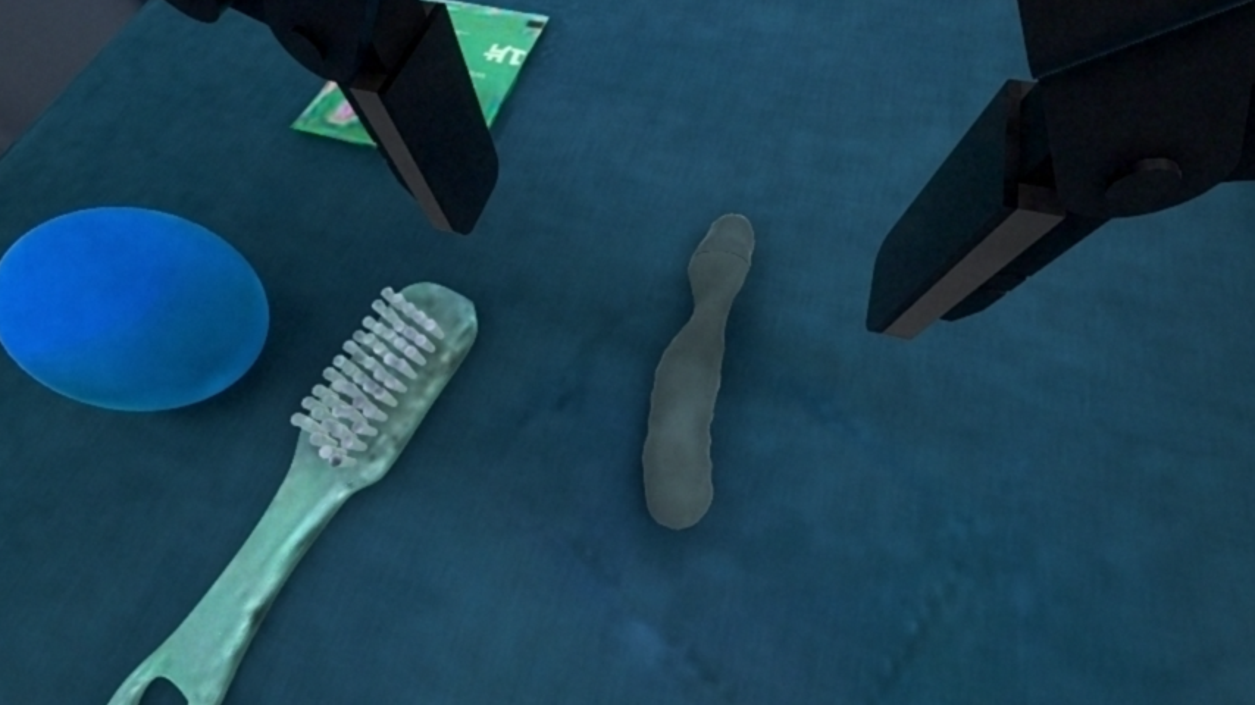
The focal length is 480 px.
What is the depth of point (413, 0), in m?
0.075
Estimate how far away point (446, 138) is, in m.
0.090
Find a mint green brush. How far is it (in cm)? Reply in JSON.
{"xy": [437, 334], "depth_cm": 16.3}
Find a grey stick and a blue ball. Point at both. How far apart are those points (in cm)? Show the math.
Grey stick: at (685, 409), depth ~ 14.0 cm
Blue ball: at (166, 337), depth ~ 13.4 cm
Gap across the image ~ 14.9 cm
Depth gap = 14.0 - 13.4 = 0.6 cm
Total distance = sqrt(gap across the image**2 + depth gap**2) = sqrt(14.9**2 + 0.6**2) = 14.9 cm
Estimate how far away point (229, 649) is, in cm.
13.8
